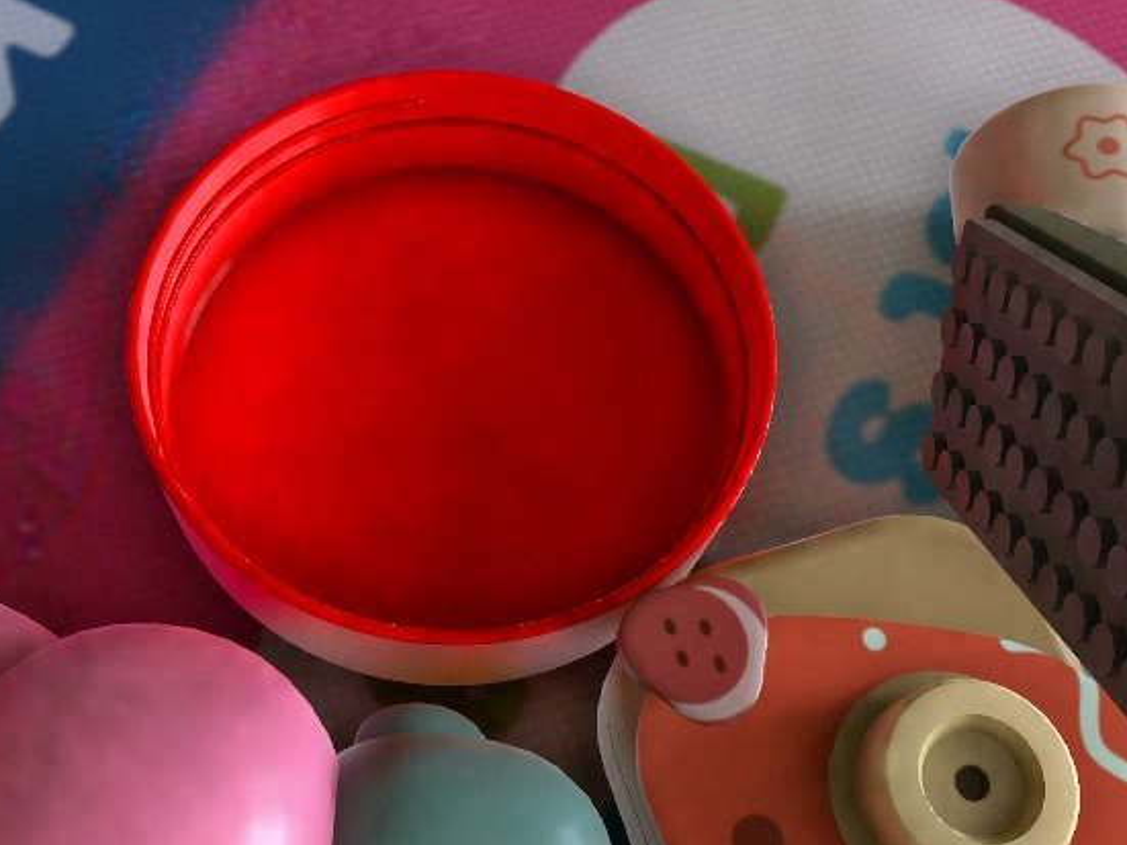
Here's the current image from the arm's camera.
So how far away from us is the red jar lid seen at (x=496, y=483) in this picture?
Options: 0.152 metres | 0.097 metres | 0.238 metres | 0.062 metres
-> 0.152 metres
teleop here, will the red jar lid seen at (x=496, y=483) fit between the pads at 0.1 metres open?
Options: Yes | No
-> Yes
